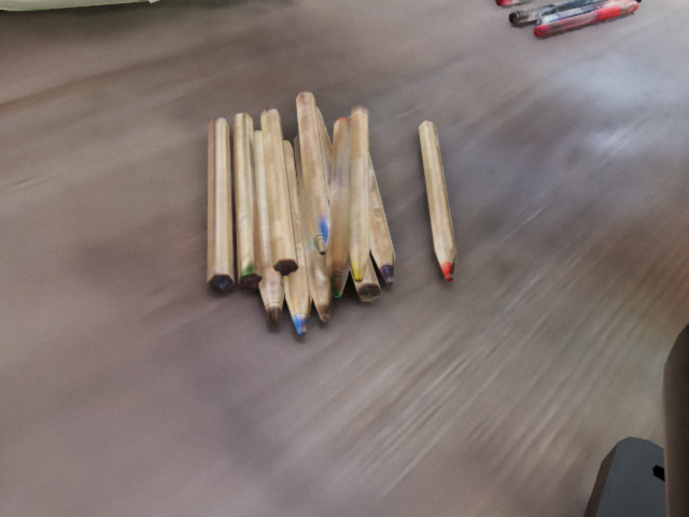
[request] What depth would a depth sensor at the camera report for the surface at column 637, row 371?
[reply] Approximately 26.7 cm.
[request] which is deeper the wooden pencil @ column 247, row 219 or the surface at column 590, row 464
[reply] The more distant is the wooden pencil @ column 247, row 219.
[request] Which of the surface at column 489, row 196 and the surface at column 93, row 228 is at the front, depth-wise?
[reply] Closer: the surface at column 93, row 228
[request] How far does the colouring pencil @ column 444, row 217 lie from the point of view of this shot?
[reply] That's 30.5 cm.
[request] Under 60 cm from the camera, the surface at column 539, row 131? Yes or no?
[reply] Yes
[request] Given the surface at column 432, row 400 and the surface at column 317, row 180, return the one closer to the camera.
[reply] Should be the surface at column 432, row 400.
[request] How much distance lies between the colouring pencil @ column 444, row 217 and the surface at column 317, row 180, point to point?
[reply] Around 6.2 cm.
